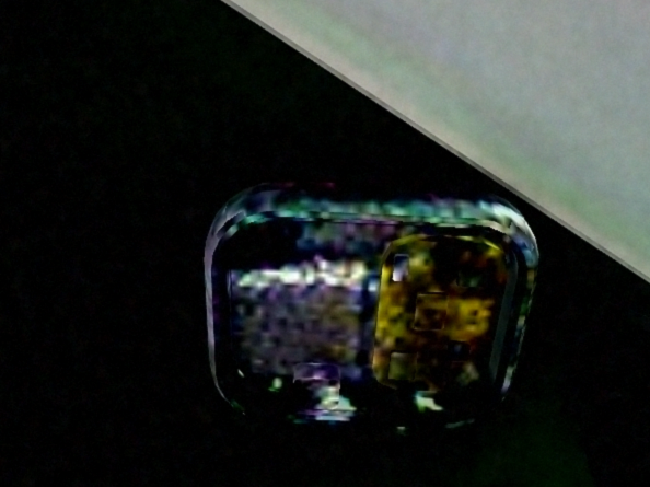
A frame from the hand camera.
Should the arm shift up or down, in the image from its camera, to be aimed at pixel (189, 59)? Up.
In the wrist view, how should the gripper be shifted to sit in line with pixel (199, 463)? Left by 0.028 metres and down by 0.034 metres.
For a straight-on approach to pixel (255, 467), what lateral and vertical repositioning does the gripper need first? Left by 0.017 metres and down by 0.035 metres.
What direction, left or right, puts the gripper in line with pixel (189, 59)? Left.
If we only count the gripper's forward direction, how far is pixel (199, 463) from the fingertips? 0.006 metres.
How far must you still advance to be level with pixel (189, 59)? 0.006 metres.
